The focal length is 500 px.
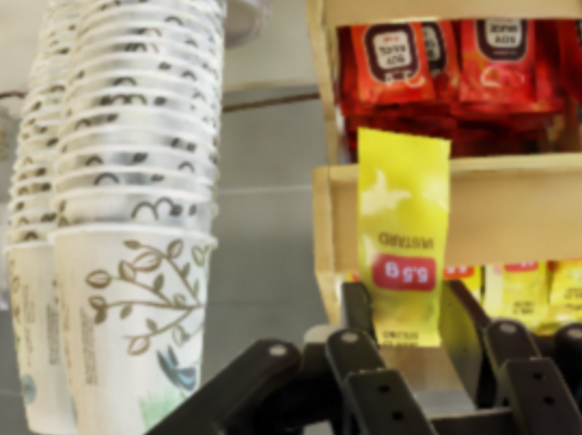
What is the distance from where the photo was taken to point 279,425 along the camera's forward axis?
119 millimetres

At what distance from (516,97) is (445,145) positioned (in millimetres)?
138

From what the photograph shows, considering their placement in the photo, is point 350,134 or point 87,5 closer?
point 87,5

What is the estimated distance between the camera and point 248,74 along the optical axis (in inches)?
18.97

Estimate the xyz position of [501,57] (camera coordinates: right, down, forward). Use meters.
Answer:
(0.116, -0.089, 0.251)

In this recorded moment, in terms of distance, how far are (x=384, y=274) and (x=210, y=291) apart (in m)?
0.314

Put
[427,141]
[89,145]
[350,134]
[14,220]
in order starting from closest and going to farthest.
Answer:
1. [427,141]
2. [89,145]
3. [14,220]
4. [350,134]

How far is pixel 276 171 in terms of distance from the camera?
1.545 ft

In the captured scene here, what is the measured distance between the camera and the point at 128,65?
0.748ft

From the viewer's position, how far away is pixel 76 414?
0.210m

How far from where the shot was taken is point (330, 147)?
0.971ft

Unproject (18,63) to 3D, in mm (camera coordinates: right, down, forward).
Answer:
(-336, -187, 535)

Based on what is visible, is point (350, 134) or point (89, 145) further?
point (350, 134)

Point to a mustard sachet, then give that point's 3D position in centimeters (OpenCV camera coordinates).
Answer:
[402, 179], at (3.5, -1.2, 15.5)

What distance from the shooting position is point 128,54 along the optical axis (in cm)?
22.5

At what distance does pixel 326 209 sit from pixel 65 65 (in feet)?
0.651

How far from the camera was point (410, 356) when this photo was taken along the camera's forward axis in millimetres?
346

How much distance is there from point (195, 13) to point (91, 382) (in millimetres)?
192
